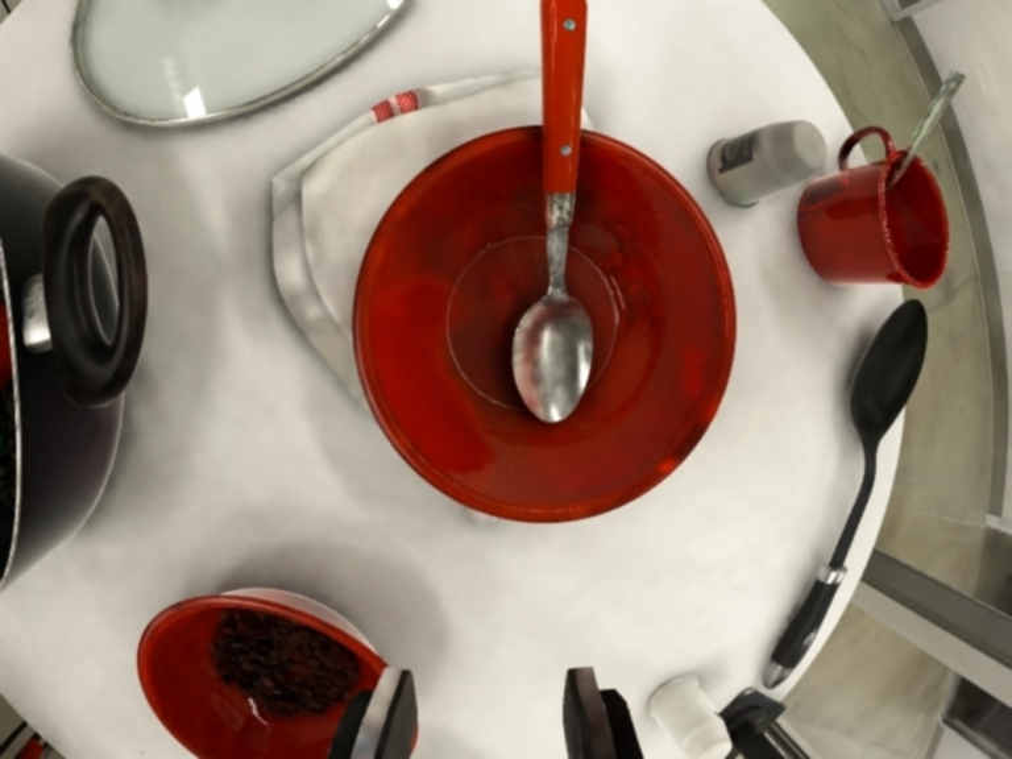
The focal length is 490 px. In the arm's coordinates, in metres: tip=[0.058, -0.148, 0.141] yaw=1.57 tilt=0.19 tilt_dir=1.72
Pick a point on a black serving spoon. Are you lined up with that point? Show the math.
Black serving spoon: at (896, 355)
Spot straight below the gripper: (447, 491)
Gap right in the image ≈ 0.338 m
Gap up in the image ≈ 0.074 m
Image right, in the arm's axes = (cos(yaw), sin(yaw)) = (cos(1.57), sin(1.57)) = (0.001, 1.000)
Image up, in the arm's axes = (-sin(yaw), cos(yaw)) = (-1.000, 0.001)
Move = gap right × image right + gap up × image up = 0.338 × (0.001, 1.000) + 0.074 × (-1.000, 0.001) = (-0.074, 0.338) m
Goal = tip + move = (0.058, -0.148) + (-0.074, 0.338) = (-0.016, 0.190) m
Length of the move = √((-0.074)² + 0.338²) = 0.346 m
Lined up (within 0.02 m)? 0.346 ≥ 0.02, so no
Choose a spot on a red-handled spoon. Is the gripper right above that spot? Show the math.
Red-handled spoon: at (551, 344)
Spot straight below the gripper: (447, 491)
Gap right in the image ≈ 0.050 m
Gap up in the image ≈ 0.080 m
Image right, in the arm's axes = (cos(yaw), sin(yaw)) = (cos(1.57), sin(1.57)) = (0.001, 1.000)
Image up, in the arm's axes = (-sin(yaw), cos(yaw)) = (-1.000, 0.001)
Move = gap right × image right + gap up × image up = 0.050 × (0.001, 1.000) + 0.080 × (-1.000, 0.001) = (-0.080, 0.050) m
Goal = tip + move = (0.058, -0.148) + (-0.080, 0.050) = (-0.022, -0.098) m
Length of the move = √((-0.080)² + 0.050²) = 0.094 m
Lined up (within 0.02 m)? 0.094 ≥ 0.02, so no
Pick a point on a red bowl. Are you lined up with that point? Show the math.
Red bowl: at (199, 726)
Spot straight below the gripper: (447, 491)
Gap right in the image ≈ -0.170 m
Gap up in the image ≈ -0.147 m
Image right, in the arm's axes = (cos(yaw), sin(yaw)) = (cos(1.57), sin(1.57)) = (0.001, 1.000)
Image up, in the arm's axes = (-sin(yaw), cos(yaw)) = (-1.000, 0.001)
Move = gap right × image right + gap up × image up = -0.170 × (0.001, 1.000) + (-0.147) × (-1.000, 0.001) = (0.147, -0.170) m
Goal = tip + move = (0.058, -0.148) + (0.147, -0.170) = (0.205, -0.318) m
Length of the move = √(0.147² + (-0.170)²) = 0.225 m
Lined up (within 0.02 m)? 0.225 ≥ 0.02, so no
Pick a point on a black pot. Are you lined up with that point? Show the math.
Black pot: at (84, 345)
Spot straight below the gripper: (447, 491)
Gap right in the image ≈ -0.128 m
Gap up in the image ≈ 0.090 m
Image right, in the arm's axes = (cos(yaw), sin(yaw)) = (cos(1.57), sin(1.57)) = (0.001, 1.000)
Image up, in the arm's axes = (-sin(yaw), cos(yaw)) = (-1.000, 0.001)
Move = gap right × image right + gap up × image up = -0.128 × (0.001, 1.000) + 0.090 × (-1.000, 0.001) = (-0.090, -0.128) m
Goal = tip + move = (0.058, -0.148) + (-0.090, -0.128) = (-0.032, -0.276) m
Length of the move = √((-0.090)² + (-0.128)²) = 0.156 m
Lined up (within 0.02 m)? 0.156 ≥ 0.02, so no
